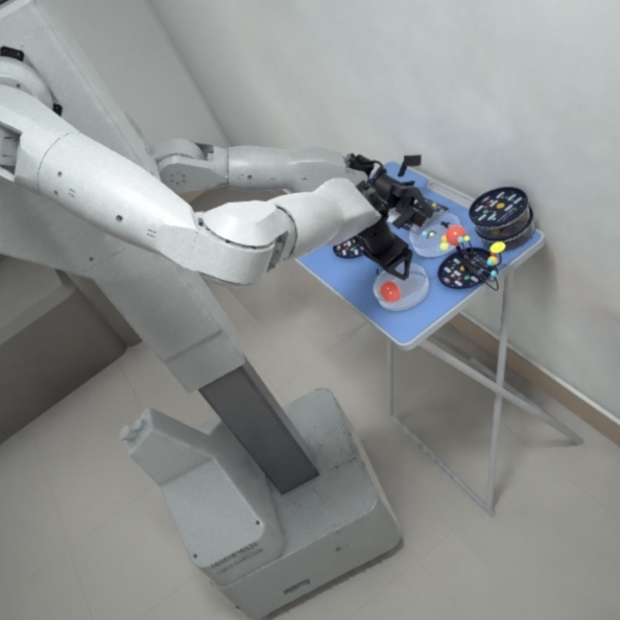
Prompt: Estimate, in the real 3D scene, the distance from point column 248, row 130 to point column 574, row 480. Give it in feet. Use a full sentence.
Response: The distance from point column 248, row 130 to point column 574, row 480 is 6.9 feet.

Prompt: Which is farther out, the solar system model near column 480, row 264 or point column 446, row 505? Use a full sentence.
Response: Checking the solar system model near column 480, row 264 against point column 446, row 505, the farther from the camera turns out to be point column 446, row 505.

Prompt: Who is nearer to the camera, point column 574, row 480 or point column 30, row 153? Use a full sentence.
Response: Of point column 574, row 480 and point column 30, row 153, nearest the camera position is point column 30, row 153.

